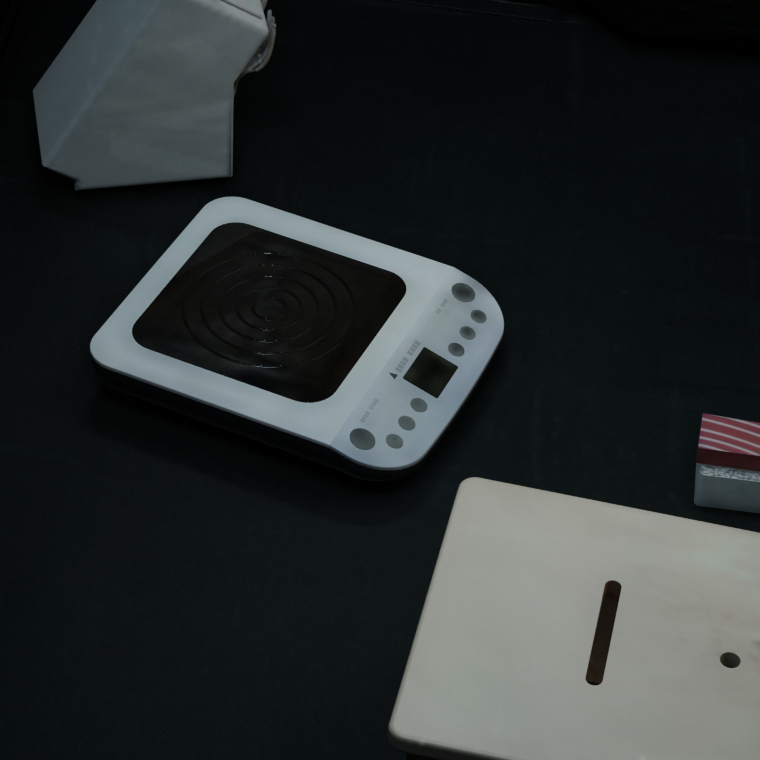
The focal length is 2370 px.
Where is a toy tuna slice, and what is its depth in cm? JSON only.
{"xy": [721, 439], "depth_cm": 116.8}
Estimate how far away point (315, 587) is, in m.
1.13
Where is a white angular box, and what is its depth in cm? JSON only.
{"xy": [112, 126], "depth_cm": 131.0}
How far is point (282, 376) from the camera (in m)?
1.19
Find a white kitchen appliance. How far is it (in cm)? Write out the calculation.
Pixel: (322, 299)
Edges: (143, 277), (470, 396)
Apparent span = sqrt((470 - 143)**2 + (396 - 277)**2) = 348 px
Physical span ~ 18.4 cm
Depth = focal length * physical span / apparent span = 2370 * 18.4 / 348 = 125.3 cm
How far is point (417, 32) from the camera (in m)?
1.48
